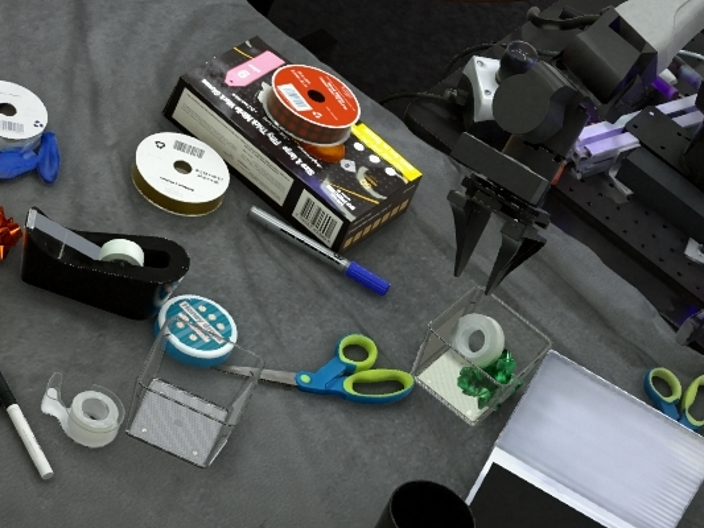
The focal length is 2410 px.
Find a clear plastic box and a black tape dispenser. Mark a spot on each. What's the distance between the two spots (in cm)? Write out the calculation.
Clear plastic box: at (441, 379), depth ≈ 237.3 cm
Black tape dispenser: at (42, 260), depth ≈ 227.2 cm
Gap across the image ≈ 39.4 cm
Depth gap = 237.3 − 227.2 = 10.1 cm
Total distance = √(gap across the image² + depth gap²) = √(39.4² + 10.1²) = 40.7 cm
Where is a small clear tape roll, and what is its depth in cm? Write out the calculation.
Location: (106, 428)
Edges: (42, 398), (120, 426)
Size in pixels = √((120 − 42)² + (426 − 398)²) = 83 px
Real size ≈ 7.5 cm
Distance = focal length × real size ÷ size in pixels = 2410 × 7.5 ÷ 83 = 217.8 cm
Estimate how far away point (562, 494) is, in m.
2.357
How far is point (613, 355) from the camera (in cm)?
254.0
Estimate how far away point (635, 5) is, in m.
2.301
